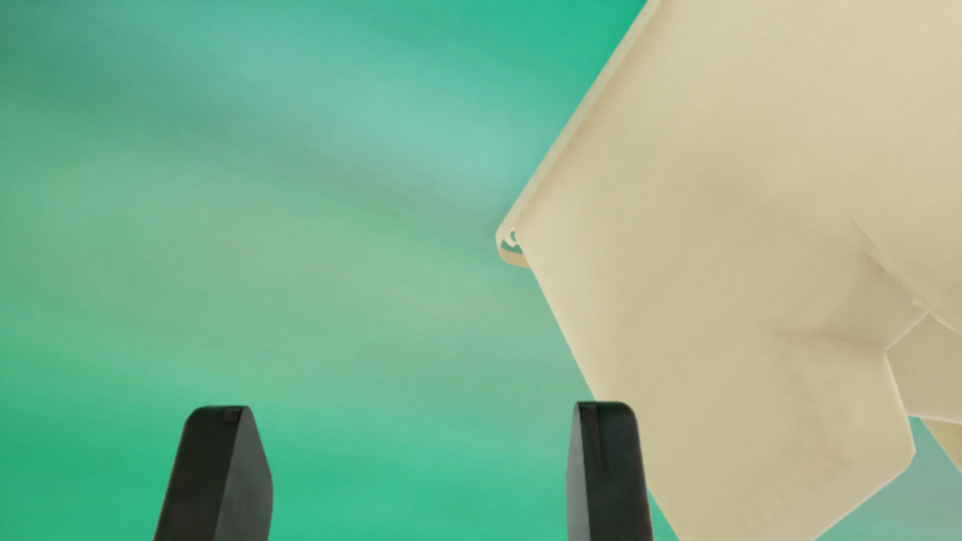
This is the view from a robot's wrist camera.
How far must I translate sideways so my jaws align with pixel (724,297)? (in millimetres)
Right 56 mm.
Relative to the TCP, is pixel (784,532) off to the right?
Yes.
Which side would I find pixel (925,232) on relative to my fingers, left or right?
Right.
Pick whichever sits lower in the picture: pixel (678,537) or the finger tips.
Pixel (678,537).
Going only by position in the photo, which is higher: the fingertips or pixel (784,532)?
The fingertips.
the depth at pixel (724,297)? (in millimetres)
181 mm.
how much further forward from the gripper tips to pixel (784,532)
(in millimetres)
23 mm.
